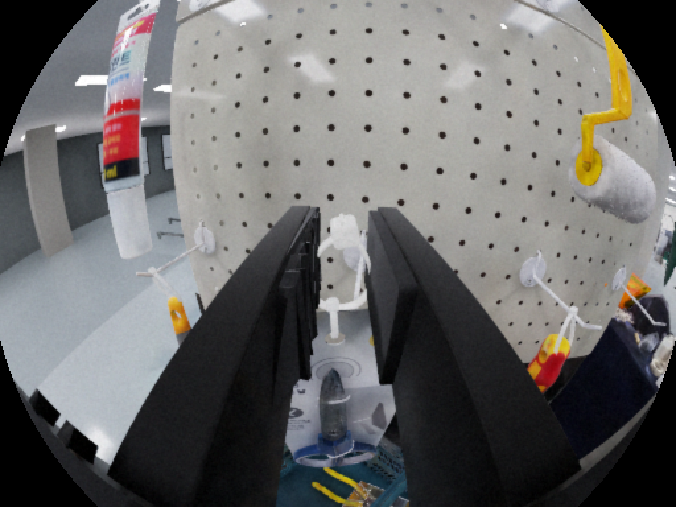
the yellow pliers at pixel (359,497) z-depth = 25 centimeters
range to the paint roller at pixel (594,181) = 7 centimeters
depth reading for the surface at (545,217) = 16 centimeters
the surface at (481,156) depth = 16 centimeters
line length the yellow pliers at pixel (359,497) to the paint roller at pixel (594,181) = 49 centimeters
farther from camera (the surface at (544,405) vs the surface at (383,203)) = the surface at (383,203)
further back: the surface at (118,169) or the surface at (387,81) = the surface at (387,81)
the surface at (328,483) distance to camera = 28 centimeters
